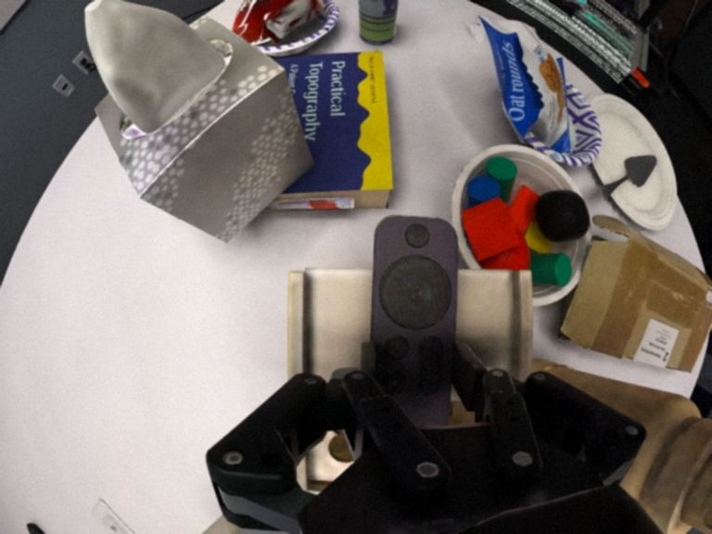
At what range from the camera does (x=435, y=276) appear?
16.0 centimetres

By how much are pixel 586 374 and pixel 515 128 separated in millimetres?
231

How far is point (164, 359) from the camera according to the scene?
298 mm

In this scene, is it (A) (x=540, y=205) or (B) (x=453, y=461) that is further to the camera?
(A) (x=540, y=205)

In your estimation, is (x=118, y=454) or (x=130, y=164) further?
(x=118, y=454)

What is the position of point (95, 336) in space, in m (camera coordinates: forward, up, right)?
(0.303, -0.092, -0.348)

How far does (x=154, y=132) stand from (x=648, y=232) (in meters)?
0.570

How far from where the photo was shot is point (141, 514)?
0.876 ft

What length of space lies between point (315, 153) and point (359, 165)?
0.143ft

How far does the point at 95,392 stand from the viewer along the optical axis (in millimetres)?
292

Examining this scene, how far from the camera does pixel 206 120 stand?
14.3cm

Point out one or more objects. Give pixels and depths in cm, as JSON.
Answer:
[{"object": "blue snack bag", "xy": [523, 92], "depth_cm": 24.8}, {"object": "white tissue", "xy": [151, 75], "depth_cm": 11.3}, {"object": "long brown cardboard box", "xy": [674, 314], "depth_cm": 22.0}, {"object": "silver tissue box", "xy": [218, 178], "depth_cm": 18.5}]

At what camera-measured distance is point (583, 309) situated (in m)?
0.238

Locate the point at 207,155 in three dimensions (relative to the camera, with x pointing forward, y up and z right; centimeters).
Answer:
(15.9, 6.6, -8.8)

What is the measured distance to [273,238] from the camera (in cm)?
31.3

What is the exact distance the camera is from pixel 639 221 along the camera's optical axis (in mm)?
287

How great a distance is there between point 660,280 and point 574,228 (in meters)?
0.143

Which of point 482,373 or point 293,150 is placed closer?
point 482,373
